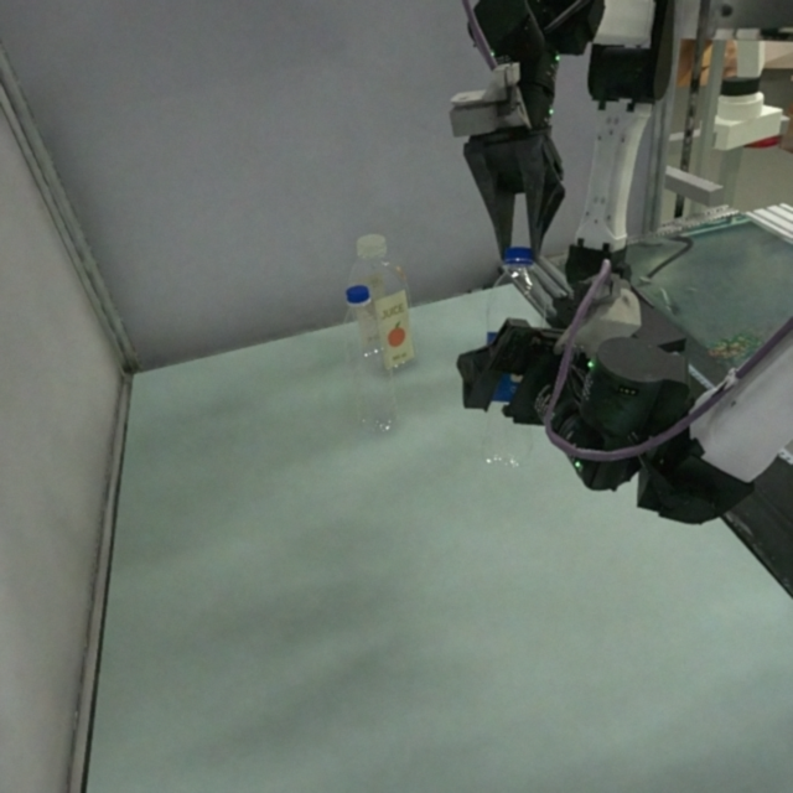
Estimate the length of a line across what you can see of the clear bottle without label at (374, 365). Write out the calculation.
Real size ≈ 5.9 cm
Opposite edges: (348, 370), (391, 363)
Size in the image = √((391 − 348)² + (370 − 363)²) = 44 px
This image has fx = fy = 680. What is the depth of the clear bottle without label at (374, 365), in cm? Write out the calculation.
Distance = focal length × real size / size in the image = 680 × 5.9 / 44 = 91.2 cm
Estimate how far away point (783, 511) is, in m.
0.782
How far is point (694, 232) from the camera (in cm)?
135.7
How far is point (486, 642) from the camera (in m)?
0.700
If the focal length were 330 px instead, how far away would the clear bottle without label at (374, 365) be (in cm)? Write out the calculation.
Distance = focal length × real size / size in the image = 330 × 5.9 / 44 = 44.3 cm
